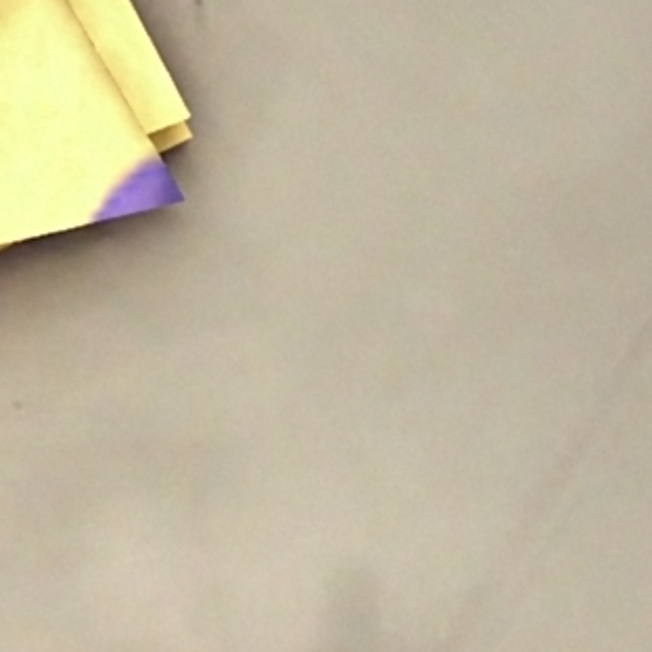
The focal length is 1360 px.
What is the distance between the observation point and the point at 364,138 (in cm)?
31.9

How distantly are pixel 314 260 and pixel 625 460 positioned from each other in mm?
87

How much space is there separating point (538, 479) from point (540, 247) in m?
0.055

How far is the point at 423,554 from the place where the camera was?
0.308m

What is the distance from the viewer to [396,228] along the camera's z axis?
0.318 meters

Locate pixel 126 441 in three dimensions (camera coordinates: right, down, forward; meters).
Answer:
(-0.044, 0.025, 0.296)

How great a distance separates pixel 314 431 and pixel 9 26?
108mm

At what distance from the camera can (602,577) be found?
317 mm

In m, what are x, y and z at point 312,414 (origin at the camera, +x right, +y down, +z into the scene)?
(-0.003, 0.020, 0.307)

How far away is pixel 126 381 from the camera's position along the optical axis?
0.298m

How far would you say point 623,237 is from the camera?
0.331 meters

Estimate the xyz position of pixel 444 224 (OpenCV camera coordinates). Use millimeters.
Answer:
(27, -23, 321)

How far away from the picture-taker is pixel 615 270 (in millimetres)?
329

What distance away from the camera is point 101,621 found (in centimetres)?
28.9

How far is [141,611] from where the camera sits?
11.48 inches

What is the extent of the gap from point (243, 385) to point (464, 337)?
0.176 feet
